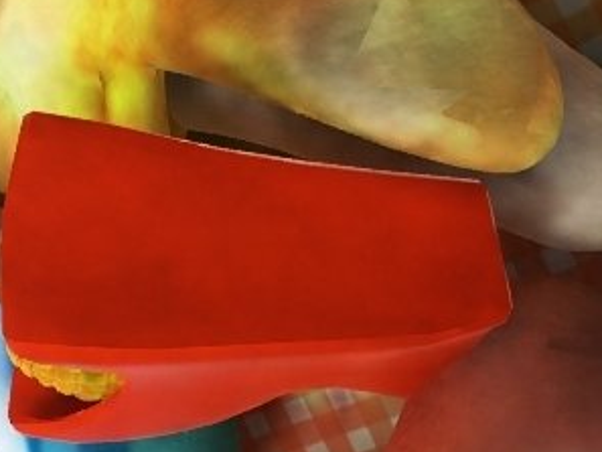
distance between pixel (x=78, y=317) and the red toy food at (x=262, y=311):
0.024 m
pixel (x=78, y=317) distance from lens:
0.169 m
straight-line distance pixel (x=550, y=428) to pixel (x=546, y=185):
0.036 m
the red toy food at (x=262, y=311) depth from viewpoint:
0.176 m
depth to pixel (x=550, y=428):
0.200 m
